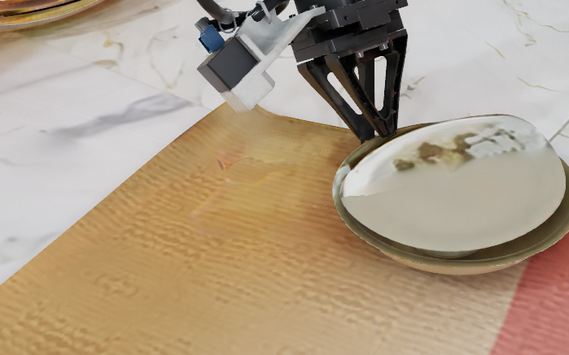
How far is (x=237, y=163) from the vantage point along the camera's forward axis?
0.622m

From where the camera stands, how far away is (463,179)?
1.616 ft

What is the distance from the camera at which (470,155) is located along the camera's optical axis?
1.686ft

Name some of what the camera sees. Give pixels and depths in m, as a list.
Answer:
- shallow round dish [465,167]: 0.502 m

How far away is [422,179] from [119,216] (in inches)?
9.13

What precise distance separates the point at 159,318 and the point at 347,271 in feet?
0.414

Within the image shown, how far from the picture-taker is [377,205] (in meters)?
0.480

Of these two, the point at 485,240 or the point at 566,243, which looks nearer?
the point at 485,240

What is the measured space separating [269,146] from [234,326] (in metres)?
0.209

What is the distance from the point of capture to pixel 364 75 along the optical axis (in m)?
0.588

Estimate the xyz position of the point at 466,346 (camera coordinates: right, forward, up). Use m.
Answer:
(0.107, 0.436, -0.100)

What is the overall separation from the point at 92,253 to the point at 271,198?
0.137m

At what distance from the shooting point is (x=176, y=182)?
603mm

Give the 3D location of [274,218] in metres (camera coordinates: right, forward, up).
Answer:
(-0.007, 0.555, -0.031)

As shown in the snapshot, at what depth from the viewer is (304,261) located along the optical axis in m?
0.512

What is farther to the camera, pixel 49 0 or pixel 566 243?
pixel 49 0

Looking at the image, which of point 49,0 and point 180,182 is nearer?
point 180,182

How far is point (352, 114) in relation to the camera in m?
0.578
